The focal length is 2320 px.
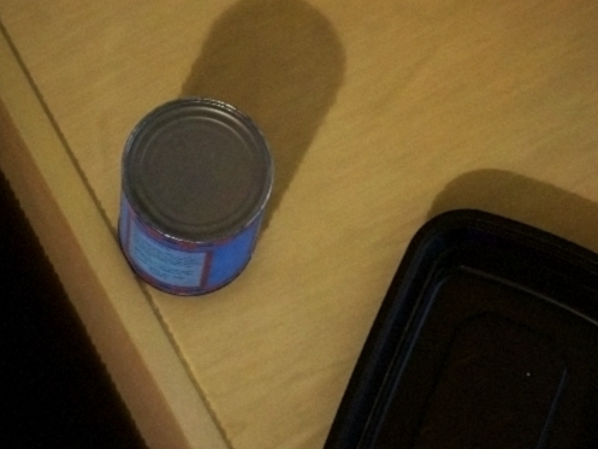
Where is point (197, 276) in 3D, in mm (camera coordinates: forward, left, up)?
(1199, 52, -27)

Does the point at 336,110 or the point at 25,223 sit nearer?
the point at 336,110

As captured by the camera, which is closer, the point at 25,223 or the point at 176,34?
the point at 176,34

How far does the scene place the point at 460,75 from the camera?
50.67 inches

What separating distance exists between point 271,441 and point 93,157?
0.598 ft

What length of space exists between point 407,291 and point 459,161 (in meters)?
0.099

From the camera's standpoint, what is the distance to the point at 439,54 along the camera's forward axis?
128.9 cm

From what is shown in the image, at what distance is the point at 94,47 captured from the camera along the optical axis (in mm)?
1272

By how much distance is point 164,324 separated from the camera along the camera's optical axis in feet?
4.053

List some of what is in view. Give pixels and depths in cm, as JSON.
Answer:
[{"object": "blue can", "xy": [212, 173], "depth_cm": 114.6}]

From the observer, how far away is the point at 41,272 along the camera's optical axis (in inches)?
59.12

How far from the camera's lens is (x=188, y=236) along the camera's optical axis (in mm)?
1134

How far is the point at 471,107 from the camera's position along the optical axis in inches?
50.50

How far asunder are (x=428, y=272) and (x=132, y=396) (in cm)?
22.4

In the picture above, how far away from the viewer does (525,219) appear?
1.268 metres

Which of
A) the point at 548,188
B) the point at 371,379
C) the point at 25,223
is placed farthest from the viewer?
the point at 25,223

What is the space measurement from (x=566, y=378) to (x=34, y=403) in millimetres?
813

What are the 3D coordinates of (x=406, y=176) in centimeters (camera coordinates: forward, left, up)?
(126.9, -5.9, 2.6)
